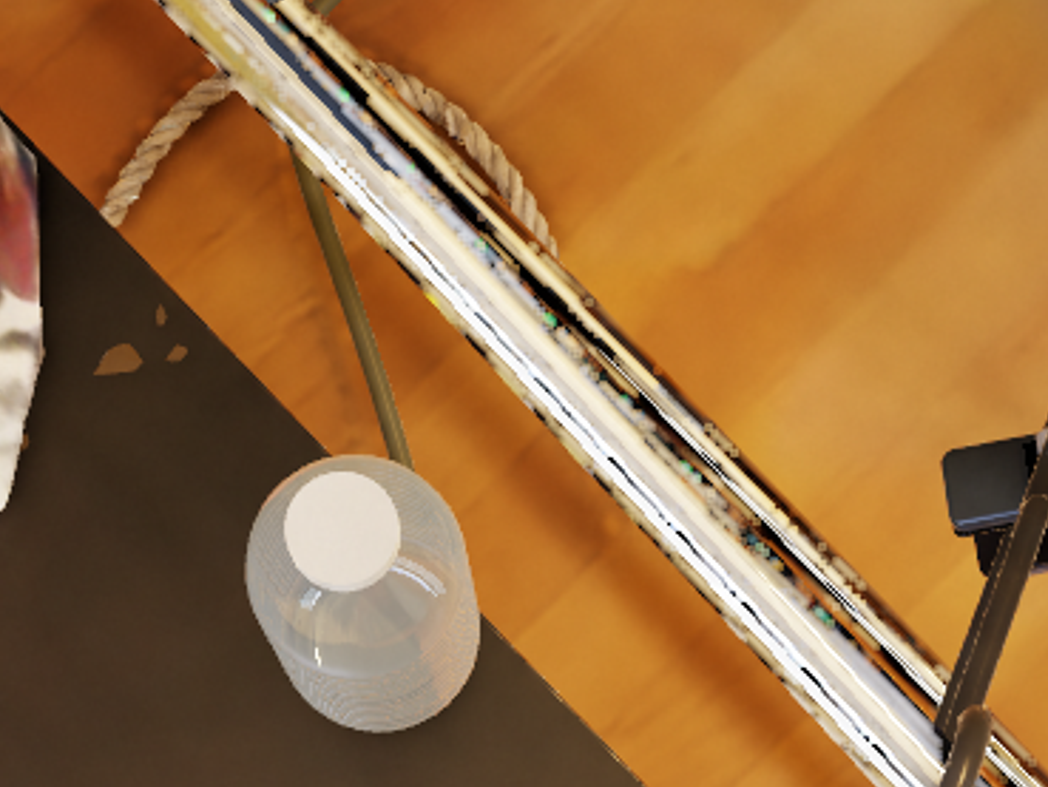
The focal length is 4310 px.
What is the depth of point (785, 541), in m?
1.67
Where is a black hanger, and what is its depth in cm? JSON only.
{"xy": [964, 725], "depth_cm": 88.6}
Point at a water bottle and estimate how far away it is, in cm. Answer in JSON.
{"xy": [381, 634], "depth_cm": 114.8}
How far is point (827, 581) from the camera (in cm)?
166.0
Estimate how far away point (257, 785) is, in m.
1.30
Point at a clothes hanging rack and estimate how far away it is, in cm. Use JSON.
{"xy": [745, 581], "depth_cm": 89.3}
